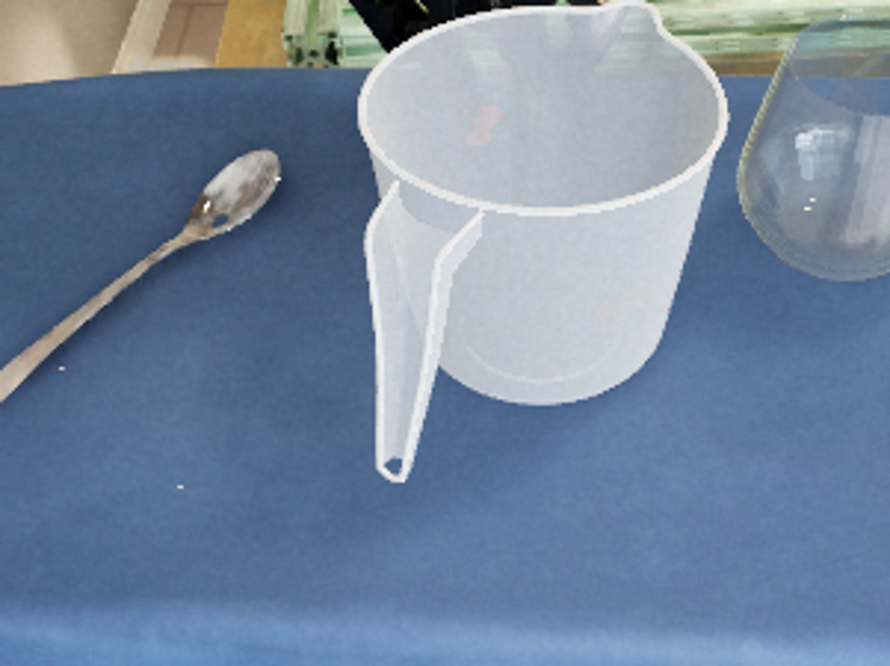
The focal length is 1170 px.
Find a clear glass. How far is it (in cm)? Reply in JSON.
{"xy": [820, 196], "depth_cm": 47.4}
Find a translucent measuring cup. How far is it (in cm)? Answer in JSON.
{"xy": [575, 247], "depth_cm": 40.0}
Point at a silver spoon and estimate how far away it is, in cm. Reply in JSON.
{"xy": [235, 185], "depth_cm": 56.8}
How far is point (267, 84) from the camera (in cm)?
63.7
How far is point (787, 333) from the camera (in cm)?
50.4
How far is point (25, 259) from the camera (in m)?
0.540
